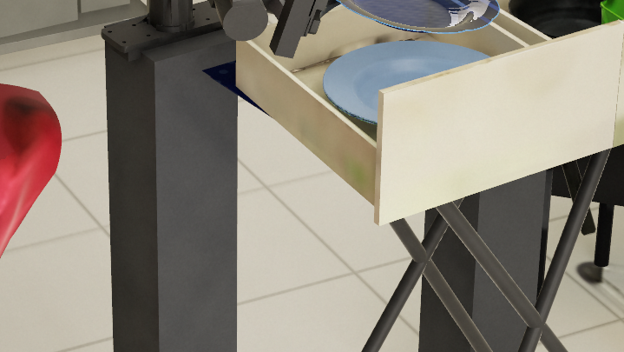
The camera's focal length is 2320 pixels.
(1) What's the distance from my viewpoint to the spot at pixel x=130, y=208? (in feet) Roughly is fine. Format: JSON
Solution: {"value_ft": 11}
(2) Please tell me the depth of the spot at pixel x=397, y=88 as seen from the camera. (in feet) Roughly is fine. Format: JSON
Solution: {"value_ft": 9}
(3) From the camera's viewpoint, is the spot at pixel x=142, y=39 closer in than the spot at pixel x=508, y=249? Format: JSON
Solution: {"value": true}
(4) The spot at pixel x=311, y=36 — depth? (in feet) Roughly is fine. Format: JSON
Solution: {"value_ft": 11}
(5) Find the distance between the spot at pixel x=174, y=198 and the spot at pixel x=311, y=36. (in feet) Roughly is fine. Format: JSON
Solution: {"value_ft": 1}
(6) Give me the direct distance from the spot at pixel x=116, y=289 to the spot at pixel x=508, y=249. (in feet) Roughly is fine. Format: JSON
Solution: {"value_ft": 2}
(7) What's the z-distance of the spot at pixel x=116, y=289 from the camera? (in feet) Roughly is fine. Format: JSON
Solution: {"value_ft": 12}
